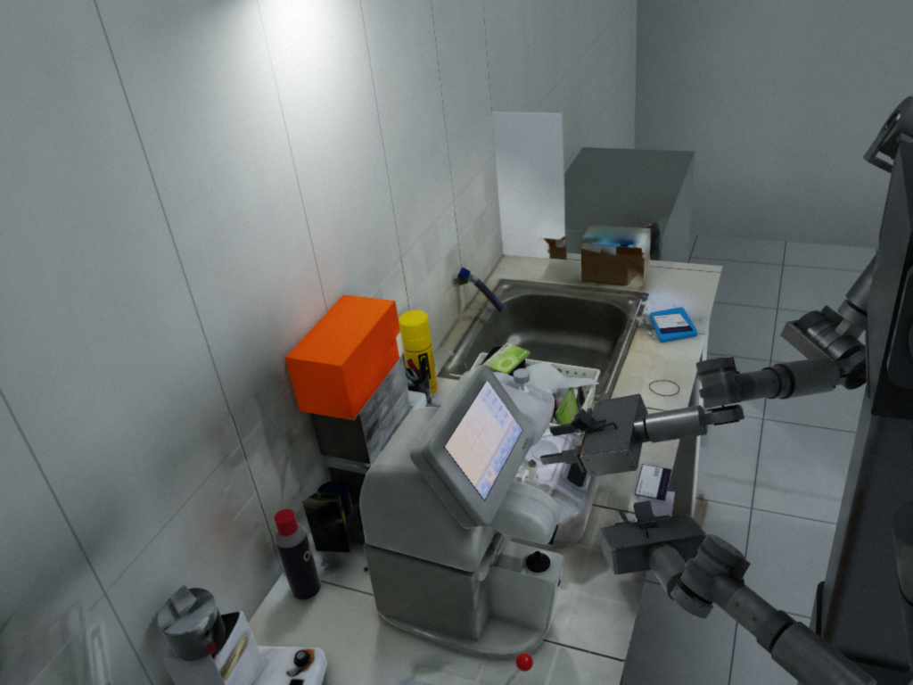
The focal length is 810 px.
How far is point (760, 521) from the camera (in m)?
2.58
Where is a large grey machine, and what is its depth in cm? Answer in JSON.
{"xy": [471, 585], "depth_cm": 118.4}
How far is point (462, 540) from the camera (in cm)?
113.5
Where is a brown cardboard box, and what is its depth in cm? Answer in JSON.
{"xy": [618, 251], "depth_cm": 209.5}
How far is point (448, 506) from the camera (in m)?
1.07
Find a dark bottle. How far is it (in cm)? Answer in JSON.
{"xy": [296, 537], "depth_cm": 132.5}
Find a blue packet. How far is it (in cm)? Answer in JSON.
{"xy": [670, 319], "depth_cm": 197.6}
